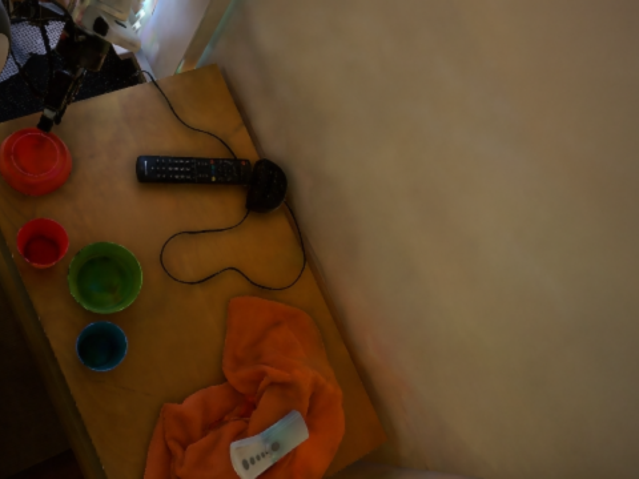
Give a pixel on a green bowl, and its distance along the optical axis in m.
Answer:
[112,272], 1.164 m

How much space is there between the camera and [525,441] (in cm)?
101.5

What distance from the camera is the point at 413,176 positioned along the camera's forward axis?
998 mm

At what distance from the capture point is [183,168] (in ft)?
4.048

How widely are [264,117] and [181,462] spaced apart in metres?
0.632

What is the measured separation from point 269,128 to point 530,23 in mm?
645

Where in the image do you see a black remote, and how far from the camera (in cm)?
(230, 166), 127.4 cm

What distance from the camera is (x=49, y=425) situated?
5.773 ft

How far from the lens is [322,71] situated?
1.086 metres

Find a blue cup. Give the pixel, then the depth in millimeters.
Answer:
(104, 346), 1132 millimeters

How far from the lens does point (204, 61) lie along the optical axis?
1429mm

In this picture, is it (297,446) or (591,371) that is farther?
(297,446)

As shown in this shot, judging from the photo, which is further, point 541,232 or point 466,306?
point 466,306

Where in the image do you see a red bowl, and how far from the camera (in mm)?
[29, 155], 1108 mm

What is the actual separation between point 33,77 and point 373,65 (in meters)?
0.919

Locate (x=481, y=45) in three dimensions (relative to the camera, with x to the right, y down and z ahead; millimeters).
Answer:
(185, -222, 805)

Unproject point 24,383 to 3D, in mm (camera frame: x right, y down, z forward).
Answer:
(-762, 374, 1756)

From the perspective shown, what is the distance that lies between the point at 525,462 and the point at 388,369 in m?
0.309

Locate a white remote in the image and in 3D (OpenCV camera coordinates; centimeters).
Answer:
(288, 433), at (-4.8, 29.8, 106.7)

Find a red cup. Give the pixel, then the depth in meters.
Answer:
[43,248], 1.126 meters

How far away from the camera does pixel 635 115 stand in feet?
2.234

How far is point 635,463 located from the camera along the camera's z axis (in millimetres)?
853
